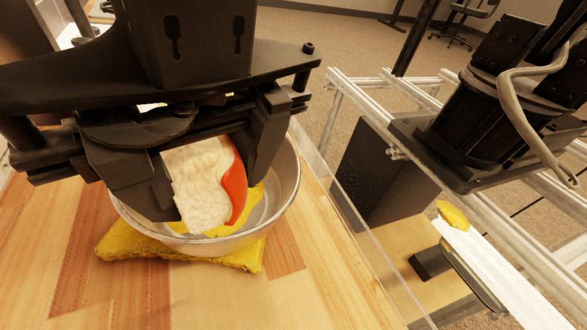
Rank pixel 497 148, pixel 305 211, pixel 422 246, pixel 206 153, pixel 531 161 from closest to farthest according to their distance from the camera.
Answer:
pixel 206 153 < pixel 305 211 < pixel 497 148 < pixel 531 161 < pixel 422 246

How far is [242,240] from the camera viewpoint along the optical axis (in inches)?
5.20

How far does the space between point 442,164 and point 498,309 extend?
0.468 ft

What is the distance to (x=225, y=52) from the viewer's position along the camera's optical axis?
0.203ft

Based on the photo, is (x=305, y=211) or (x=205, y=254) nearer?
(x=205, y=254)

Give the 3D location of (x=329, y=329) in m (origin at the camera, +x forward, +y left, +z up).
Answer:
(0.143, -0.023, -0.102)

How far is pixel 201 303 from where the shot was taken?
0.465 feet

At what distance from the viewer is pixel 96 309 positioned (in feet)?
0.431

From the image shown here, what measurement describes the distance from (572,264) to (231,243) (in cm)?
34.5

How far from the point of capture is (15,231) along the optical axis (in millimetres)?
154

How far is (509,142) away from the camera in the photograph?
0.229m

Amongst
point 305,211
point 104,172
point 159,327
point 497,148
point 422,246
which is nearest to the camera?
point 104,172

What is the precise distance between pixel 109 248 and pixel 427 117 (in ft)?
1.322

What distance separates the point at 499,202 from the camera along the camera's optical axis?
1.072 m

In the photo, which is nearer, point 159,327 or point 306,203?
point 159,327

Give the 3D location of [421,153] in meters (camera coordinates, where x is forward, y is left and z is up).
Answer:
(0.285, -0.158, 0.014)

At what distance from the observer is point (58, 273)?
5.54 inches

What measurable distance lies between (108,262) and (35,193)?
0.294 ft

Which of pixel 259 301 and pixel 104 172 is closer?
pixel 104 172

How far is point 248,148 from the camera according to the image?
0.325 ft

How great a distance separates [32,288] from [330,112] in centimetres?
52.3

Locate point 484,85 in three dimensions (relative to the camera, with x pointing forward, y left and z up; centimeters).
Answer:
(21.4, -17.7, 7.4)
